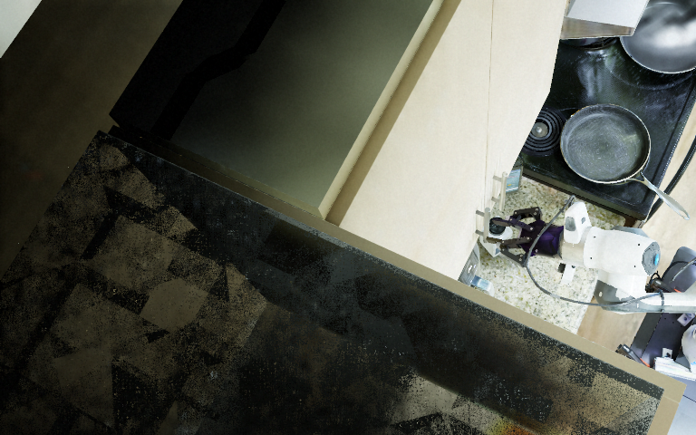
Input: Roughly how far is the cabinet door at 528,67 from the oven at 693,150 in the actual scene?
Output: 1.23 meters
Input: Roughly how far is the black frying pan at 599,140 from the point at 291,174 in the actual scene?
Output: 1.88 meters
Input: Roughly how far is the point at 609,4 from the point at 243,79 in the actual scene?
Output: 1.15 meters
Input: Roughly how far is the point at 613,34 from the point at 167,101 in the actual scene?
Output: 1.23 meters
